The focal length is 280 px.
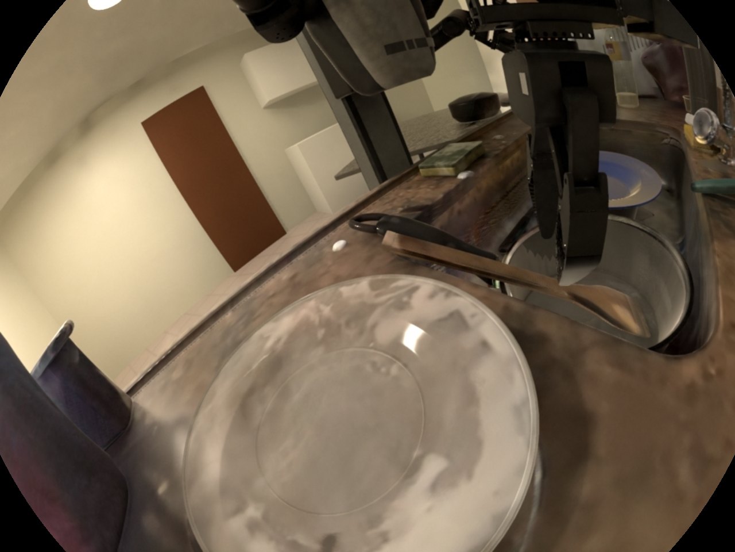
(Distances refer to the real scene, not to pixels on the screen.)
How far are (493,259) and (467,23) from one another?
868 mm

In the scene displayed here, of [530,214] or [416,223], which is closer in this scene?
[416,223]

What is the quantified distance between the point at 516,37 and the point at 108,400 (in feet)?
1.687

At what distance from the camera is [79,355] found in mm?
197

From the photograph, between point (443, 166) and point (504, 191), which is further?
point (504, 191)

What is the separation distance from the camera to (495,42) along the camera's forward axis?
57.5 cm

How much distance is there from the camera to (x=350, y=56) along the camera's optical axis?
18.25 inches

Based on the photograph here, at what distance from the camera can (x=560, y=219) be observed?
14.6 centimetres

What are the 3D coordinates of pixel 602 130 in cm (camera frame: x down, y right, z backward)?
(-30.1, 48.6, -38.4)

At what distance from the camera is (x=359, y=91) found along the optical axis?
0.561m

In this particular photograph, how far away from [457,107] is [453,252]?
108.3 cm

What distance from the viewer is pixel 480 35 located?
0.601 m

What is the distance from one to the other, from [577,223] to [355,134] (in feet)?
2.418

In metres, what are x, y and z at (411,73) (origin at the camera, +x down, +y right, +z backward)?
(-0.443, 0.096, -0.501)

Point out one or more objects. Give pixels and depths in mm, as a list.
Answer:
- dark pot (468, 107): 977 mm
- wooden utensil (616, 310): 207 mm

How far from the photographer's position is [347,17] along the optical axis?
1.286 ft

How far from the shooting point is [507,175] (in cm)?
42.4

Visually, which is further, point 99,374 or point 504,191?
point 504,191
